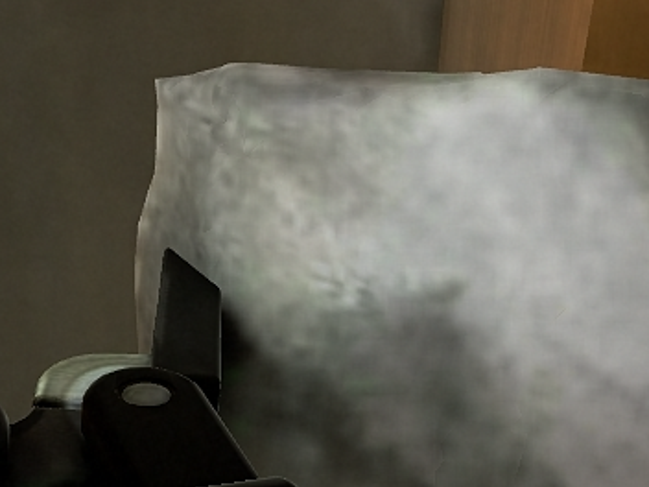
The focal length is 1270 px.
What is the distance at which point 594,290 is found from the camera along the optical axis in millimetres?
129

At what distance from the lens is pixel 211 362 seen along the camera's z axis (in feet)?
0.428

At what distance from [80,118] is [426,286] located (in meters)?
0.330

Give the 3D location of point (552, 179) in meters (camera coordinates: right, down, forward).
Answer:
(0.023, -0.006, 0.131)

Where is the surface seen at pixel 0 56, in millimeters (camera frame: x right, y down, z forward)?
(-111, -65, 429)

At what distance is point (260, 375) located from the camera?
0.481 ft

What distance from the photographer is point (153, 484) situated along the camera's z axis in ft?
0.339

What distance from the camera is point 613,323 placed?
0.128 metres

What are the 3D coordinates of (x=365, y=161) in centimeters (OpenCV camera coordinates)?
(0.5, -0.9, 14.2)

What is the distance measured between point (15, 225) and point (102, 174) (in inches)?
1.68

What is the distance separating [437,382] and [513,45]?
18.7cm

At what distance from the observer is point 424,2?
0.427 m

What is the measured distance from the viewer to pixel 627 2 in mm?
240

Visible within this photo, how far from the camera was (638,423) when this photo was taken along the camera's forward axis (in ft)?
0.421

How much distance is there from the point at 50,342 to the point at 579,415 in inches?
16.22

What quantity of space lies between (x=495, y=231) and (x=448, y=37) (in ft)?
0.964

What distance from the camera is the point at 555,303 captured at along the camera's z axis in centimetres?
13.1
